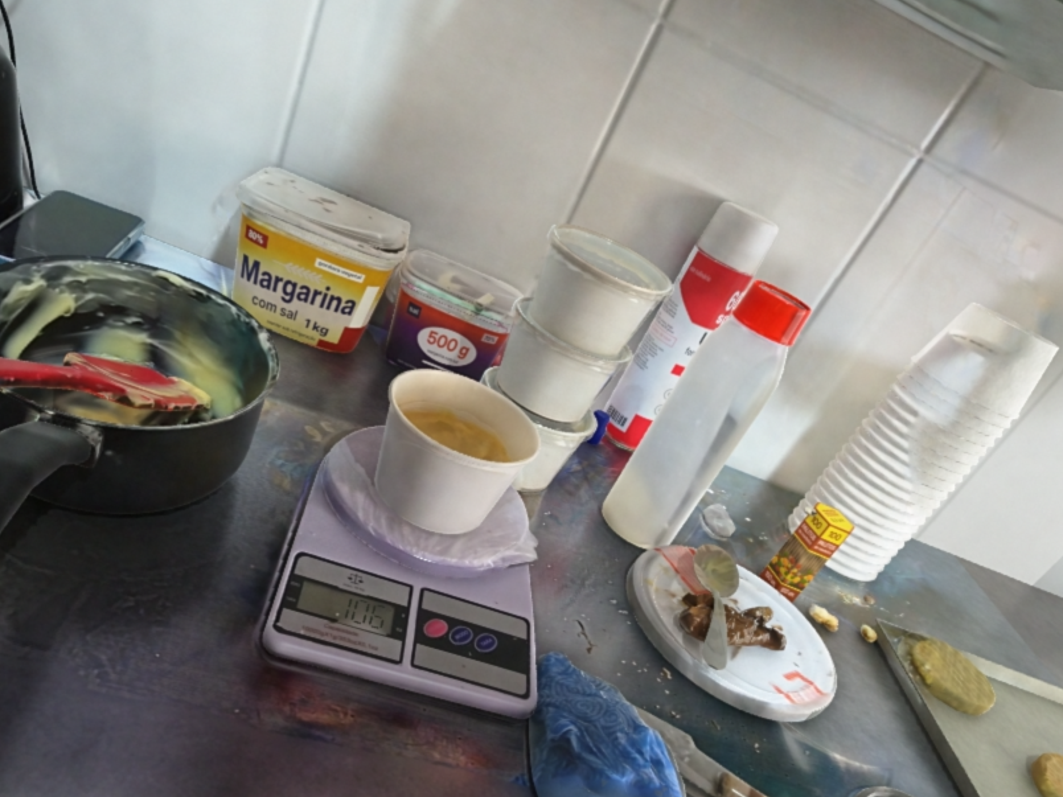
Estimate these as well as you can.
Q1. The translucent plastic bottle @ (x=685, y=439) — real length? [cm] Reply in plain English.
A1. The real-world length of the translucent plastic bottle @ (x=685, y=439) comes to approximately 19.3 cm.

Q2. To pick up the translucent plastic bottle @ (x=685, y=439), how wide is it across? [cm] Reply in plain English.
A2. The breadth of the translucent plastic bottle @ (x=685, y=439) is about 6.5 cm.

